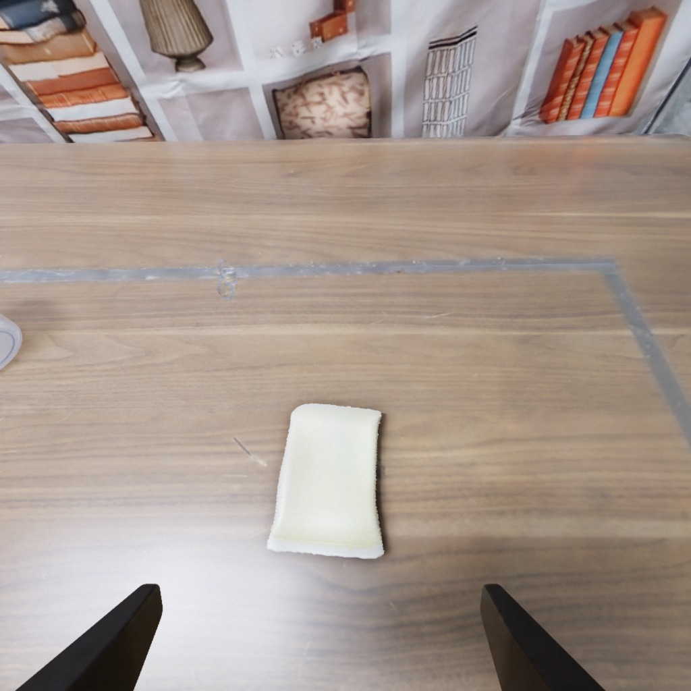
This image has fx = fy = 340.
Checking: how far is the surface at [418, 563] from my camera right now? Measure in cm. About 24.1 cm
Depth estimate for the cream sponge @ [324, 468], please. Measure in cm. About 25.9 cm
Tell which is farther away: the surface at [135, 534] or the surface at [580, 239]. The surface at [580, 239]
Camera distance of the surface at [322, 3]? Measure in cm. About 38.6 cm
